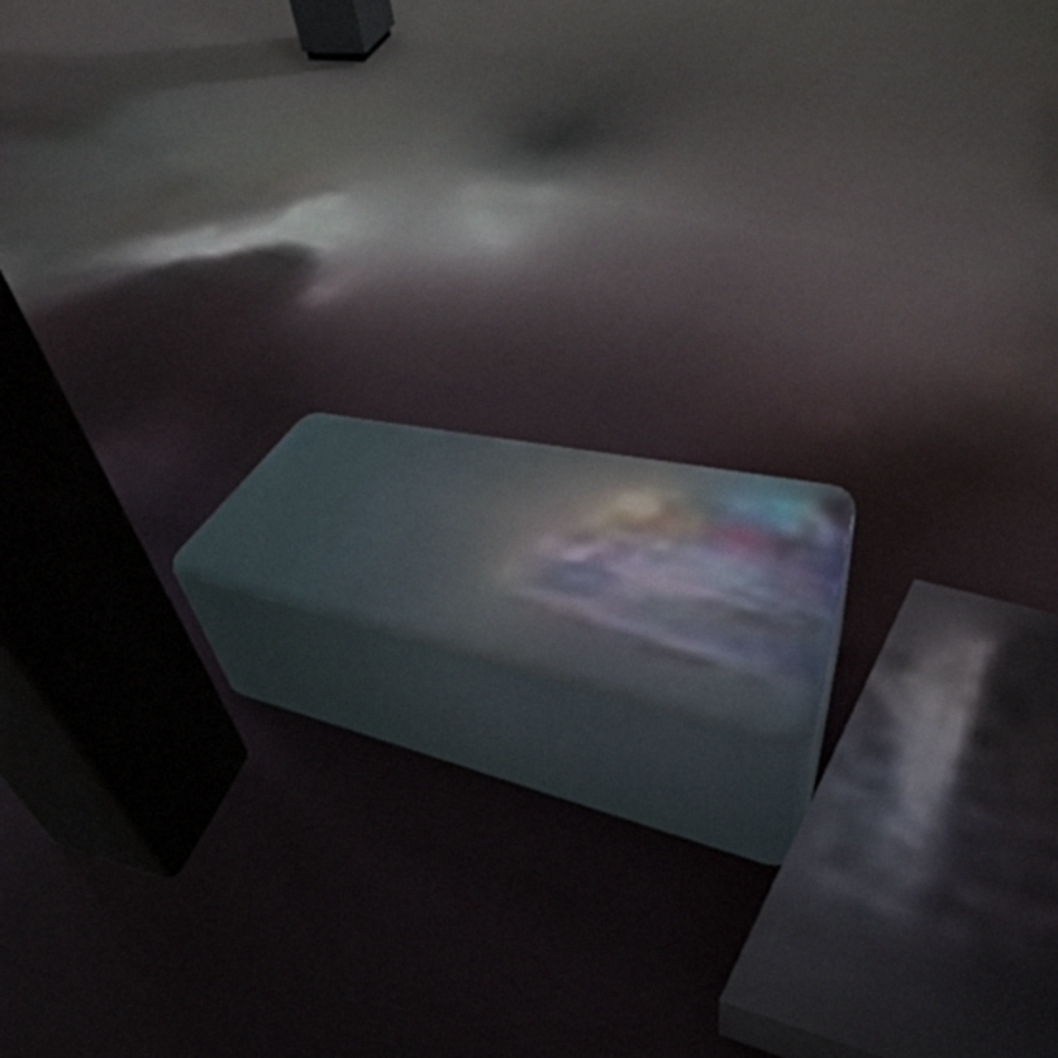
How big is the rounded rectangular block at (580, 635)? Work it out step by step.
True span: about 18.2 cm
Opposite edges: (173, 564), (832, 680)
Apparent span = sqrt((832 - 173)^2 + (680 - 564)^2) = 669 px
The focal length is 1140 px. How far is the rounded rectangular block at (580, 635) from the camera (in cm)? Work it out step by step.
Distance = focal length * true span / apparent span = 1140 * 18.2 / 669 = 31.0 cm
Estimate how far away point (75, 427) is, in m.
0.252
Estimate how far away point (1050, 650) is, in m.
0.316
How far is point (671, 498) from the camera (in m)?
0.318
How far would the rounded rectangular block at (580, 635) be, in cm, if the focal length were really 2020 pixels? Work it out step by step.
Distance = focal length * true span / apparent span = 2020 * 18.2 / 669 = 55.0 cm
